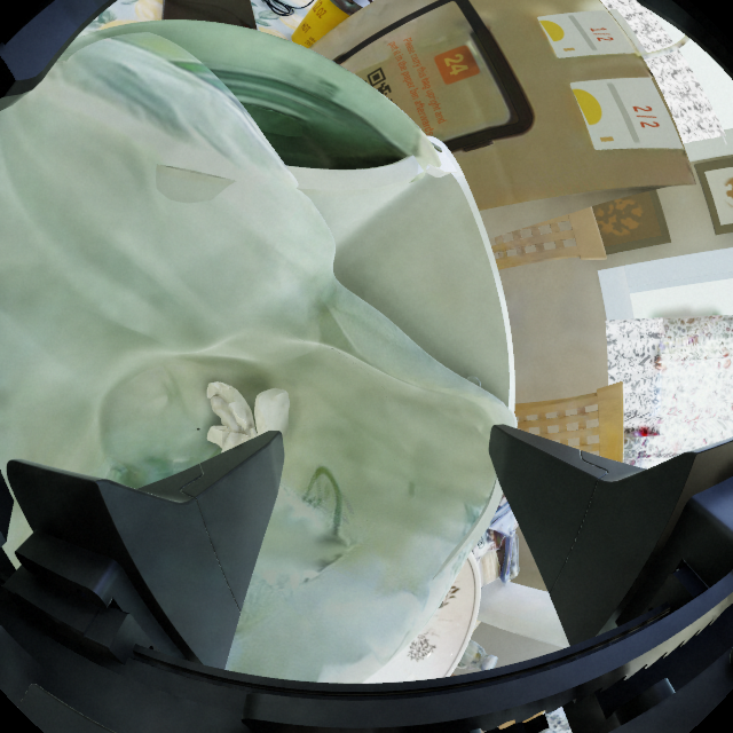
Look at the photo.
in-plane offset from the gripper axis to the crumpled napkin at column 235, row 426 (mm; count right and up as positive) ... (-108, -57)
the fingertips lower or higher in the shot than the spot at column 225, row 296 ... lower
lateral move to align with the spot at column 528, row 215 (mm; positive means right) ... 170
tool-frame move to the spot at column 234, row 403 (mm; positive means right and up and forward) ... (-100, -33, 118)
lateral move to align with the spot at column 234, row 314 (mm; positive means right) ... -59
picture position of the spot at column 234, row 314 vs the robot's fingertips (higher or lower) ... higher
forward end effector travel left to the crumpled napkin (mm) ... 131
